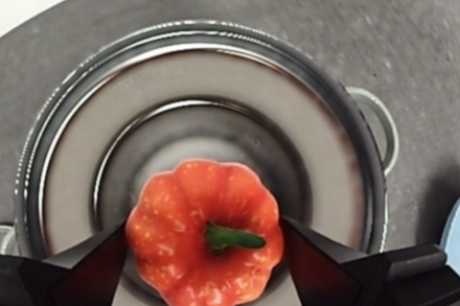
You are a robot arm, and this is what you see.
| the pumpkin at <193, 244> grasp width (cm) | 7.0 |
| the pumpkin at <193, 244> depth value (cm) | 11.0 |
